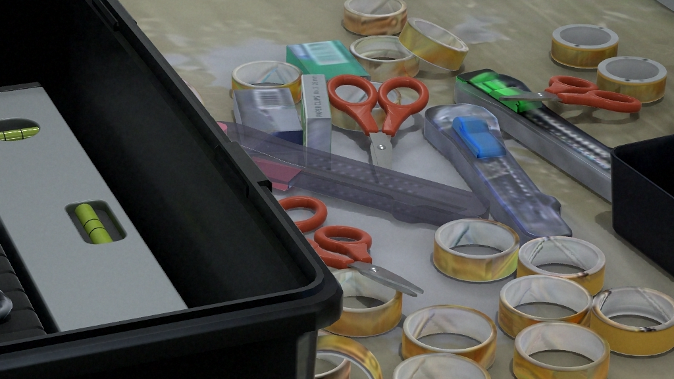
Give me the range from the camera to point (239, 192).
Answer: Its depth is about 68.3 cm.
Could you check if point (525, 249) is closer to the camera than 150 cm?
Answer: Yep
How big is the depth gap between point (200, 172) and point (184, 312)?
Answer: The gap is 13.1 cm.
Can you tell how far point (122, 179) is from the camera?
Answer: 83.7 cm from the camera.
